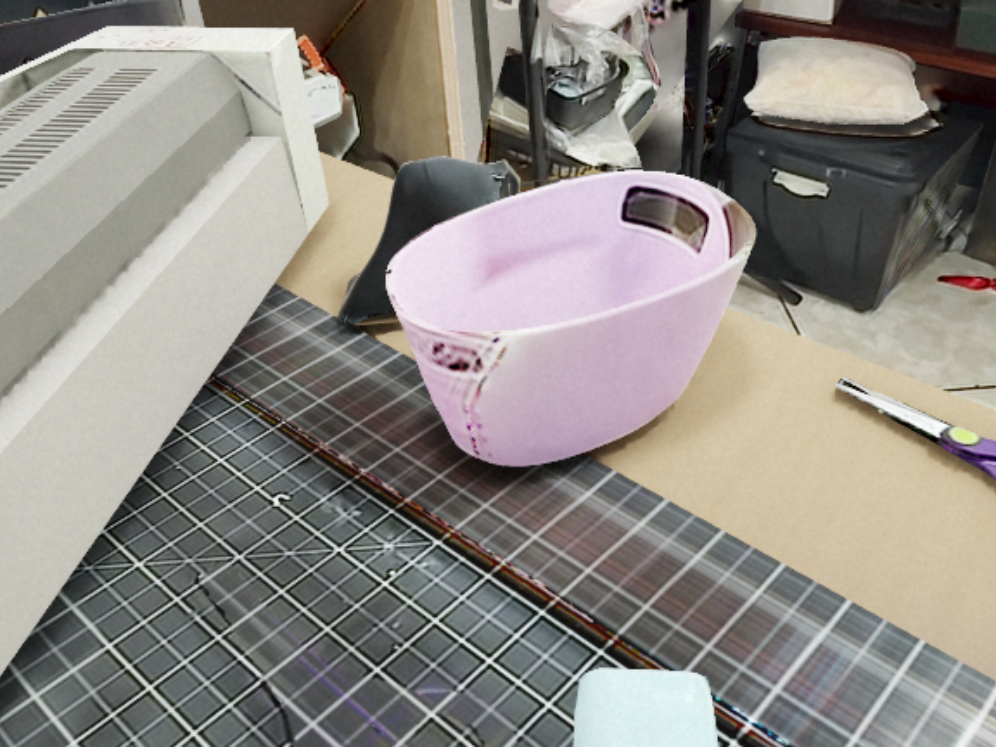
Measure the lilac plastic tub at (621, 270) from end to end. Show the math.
Physical size ≈ 13.6 cm
Edges: (421, 373), (755, 240)
Apparent size = √((755 − 421)² + (373 − 240)²) = 360 px
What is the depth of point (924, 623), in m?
0.32
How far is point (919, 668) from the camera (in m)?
0.30
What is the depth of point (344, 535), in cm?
35.8
